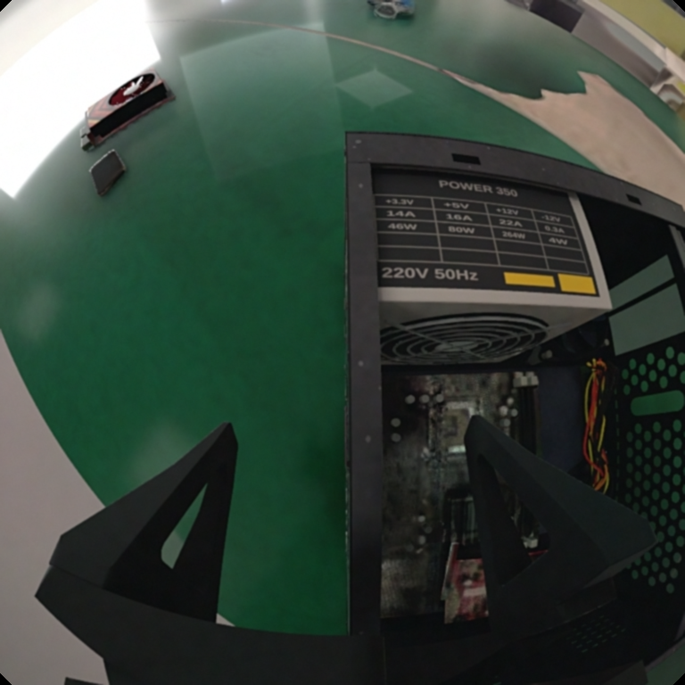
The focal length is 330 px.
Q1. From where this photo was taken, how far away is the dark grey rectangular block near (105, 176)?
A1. Approx. 35.1 centimetres.

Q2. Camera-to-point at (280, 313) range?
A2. Approx. 30.7 centimetres.

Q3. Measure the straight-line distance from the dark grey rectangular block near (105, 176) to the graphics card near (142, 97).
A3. Approx. 16.3 centimetres.

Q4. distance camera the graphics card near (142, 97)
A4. Approx. 36.6 centimetres.

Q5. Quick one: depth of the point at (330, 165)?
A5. Approx. 35.2 centimetres.

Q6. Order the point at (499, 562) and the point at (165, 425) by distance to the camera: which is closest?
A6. The point at (499, 562).

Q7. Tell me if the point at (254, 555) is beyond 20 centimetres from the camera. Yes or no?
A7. Yes.

